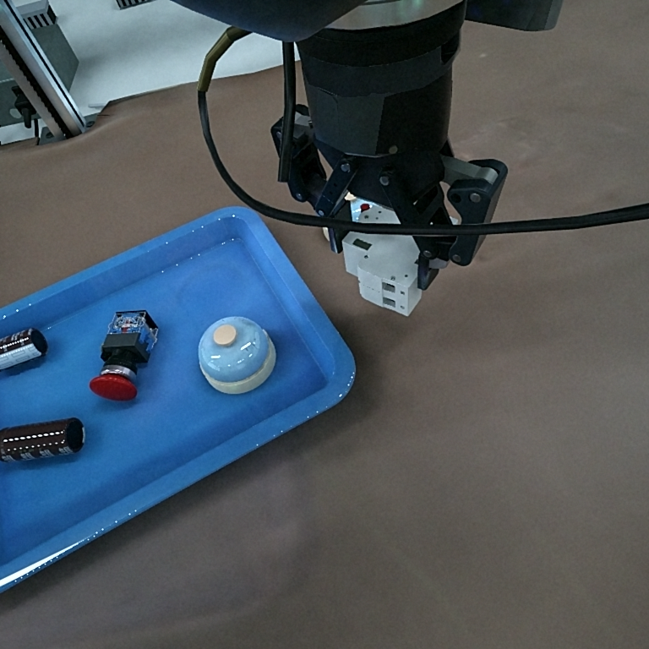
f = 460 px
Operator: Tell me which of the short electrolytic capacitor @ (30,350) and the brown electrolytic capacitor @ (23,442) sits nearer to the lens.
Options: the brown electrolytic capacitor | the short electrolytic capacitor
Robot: the brown electrolytic capacitor
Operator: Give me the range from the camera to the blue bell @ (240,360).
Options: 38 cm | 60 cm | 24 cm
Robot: 38 cm
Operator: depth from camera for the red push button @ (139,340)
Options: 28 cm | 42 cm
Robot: 42 cm
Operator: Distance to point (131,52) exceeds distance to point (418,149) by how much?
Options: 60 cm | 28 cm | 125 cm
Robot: 60 cm
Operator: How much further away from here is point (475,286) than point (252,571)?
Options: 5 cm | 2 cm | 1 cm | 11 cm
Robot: 11 cm
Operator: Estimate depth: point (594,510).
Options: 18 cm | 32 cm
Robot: 32 cm
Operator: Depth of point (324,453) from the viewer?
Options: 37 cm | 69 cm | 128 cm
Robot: 37 cm
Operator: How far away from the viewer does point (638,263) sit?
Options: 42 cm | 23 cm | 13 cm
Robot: 42 cm
